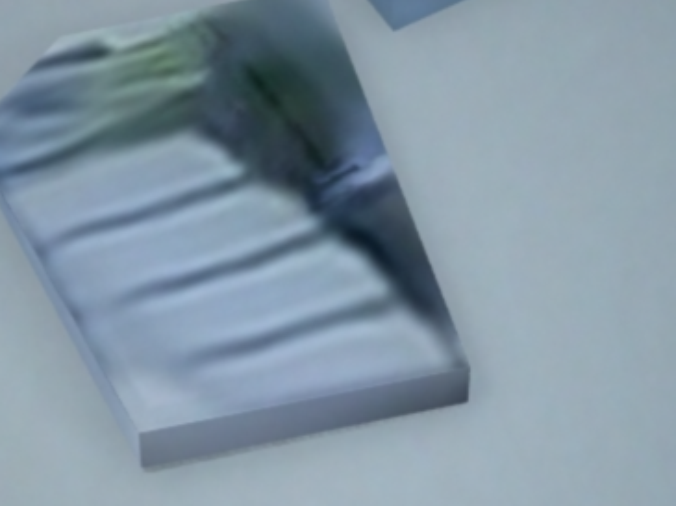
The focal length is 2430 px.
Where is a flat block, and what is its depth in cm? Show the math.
Position in the image: (263, 177)
Edge pixels: (52, 302), (394, 169)
Apparent size = √((394 - 52)² + (302 - 169)²) = 367 px
Physical size ≈ 7.4 cm
Distance from the camera = focal length · physical size / apparent size = 2430 · 7.4 / 367 = 49.0 cm
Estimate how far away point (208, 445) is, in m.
0.435
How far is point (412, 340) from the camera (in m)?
0.446
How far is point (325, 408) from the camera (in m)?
0.437
